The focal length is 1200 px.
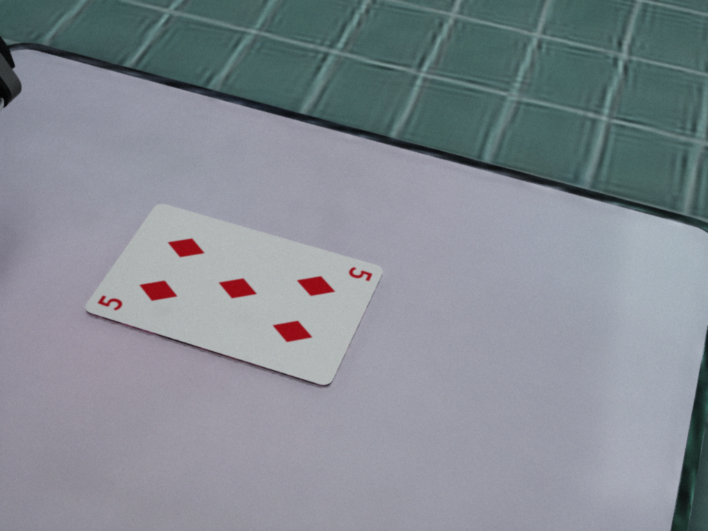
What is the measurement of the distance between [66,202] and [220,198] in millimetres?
55

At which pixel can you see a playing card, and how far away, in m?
(266, 323), 0.392 m

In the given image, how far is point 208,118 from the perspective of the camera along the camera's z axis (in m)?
0.467

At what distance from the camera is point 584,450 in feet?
1.200

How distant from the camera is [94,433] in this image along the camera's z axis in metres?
0.359

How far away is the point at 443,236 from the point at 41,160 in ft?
0.498

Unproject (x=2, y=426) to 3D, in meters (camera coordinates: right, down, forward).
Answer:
(-0.106, 0.048, 0.359)

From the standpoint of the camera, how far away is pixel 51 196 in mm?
431

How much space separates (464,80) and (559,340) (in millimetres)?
148

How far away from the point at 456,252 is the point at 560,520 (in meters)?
0.112

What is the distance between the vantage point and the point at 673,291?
416 millimetres

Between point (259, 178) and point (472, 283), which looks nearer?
point (472, 283)

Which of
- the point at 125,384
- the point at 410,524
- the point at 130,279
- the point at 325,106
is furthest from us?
the point at 325,106

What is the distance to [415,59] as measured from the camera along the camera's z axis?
0.510 meters

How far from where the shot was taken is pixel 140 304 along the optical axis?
0.394 metres

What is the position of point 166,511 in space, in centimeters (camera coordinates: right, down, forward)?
(-5.4, 7.0, 34.2)

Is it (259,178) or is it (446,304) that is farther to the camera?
(259,178)

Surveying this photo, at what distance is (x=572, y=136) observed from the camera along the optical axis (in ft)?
1.574
